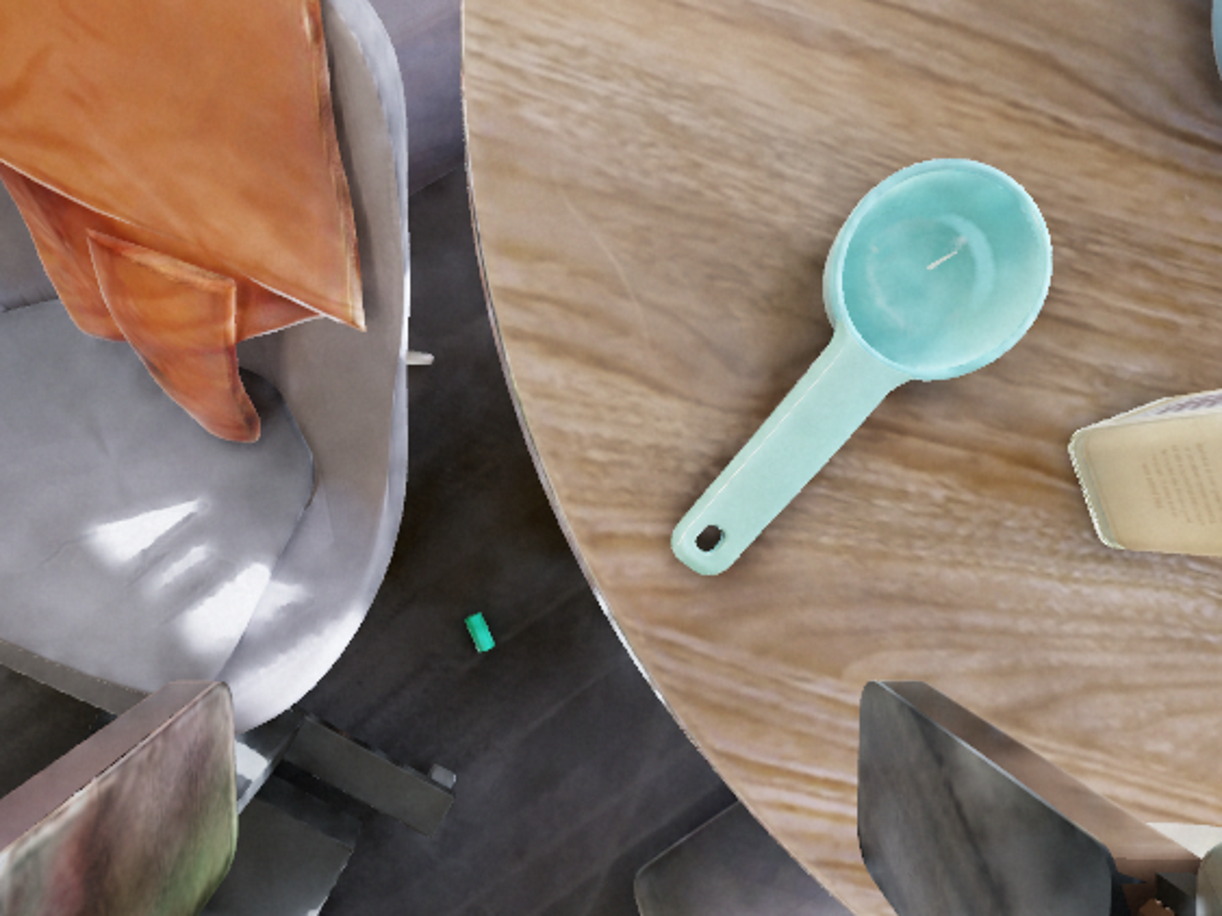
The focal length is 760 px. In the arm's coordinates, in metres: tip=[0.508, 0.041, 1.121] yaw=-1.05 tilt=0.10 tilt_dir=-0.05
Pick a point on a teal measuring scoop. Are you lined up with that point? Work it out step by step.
Teal measuring scoop: at (956, 294)
Where the gripper would land: (494, 520)
Gap right in the image: about 0.145 m
Gap up in the image: about 0.099 m
Image right, in the arm's axes = (cos(yaw), sin(yaw)) = (cos(-1.05), sin(-1.05)) = (0.498, -0.867)
Image up, in the arm's axes = (-sin(yaw), cos(yaw)) = (0.867, 0.498)
Move = gap right * image right + gap up * image up = 0.145 * (0.498, -0.867) + 0.099 * (0.867, 0.498) = (0.158, -0.076) m
New position = tip + move = (0.508, 0.041) + (0.158, -0.076) = (0.666, -0.035) m
Distance to move = sqrt(0.158^2 + (-0.076)^2) = 0.175 m
Lined up (within 0.02 m)? 0.175 >= 0.02, so no
